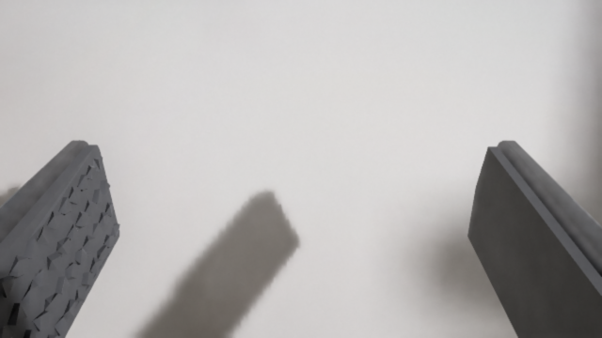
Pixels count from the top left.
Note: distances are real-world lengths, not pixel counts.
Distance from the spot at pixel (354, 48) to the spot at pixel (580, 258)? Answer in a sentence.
The estimated distance from the spot at pixel (354, 48) to the spot at pixel (580, 258) is 13.2 centimeters.

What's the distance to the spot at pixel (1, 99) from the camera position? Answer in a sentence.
The estimated depth of the spot at pixel (1, 99) from the camera is 16.6 centimeters.

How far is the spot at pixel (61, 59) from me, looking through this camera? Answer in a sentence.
Looking through the camera, the spot at pixel (61, 59) is about 17.0 centimeters away.

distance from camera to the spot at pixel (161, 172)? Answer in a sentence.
The spot at pixel (161, 172) appears at a camera distance of 16.9 centimeters.

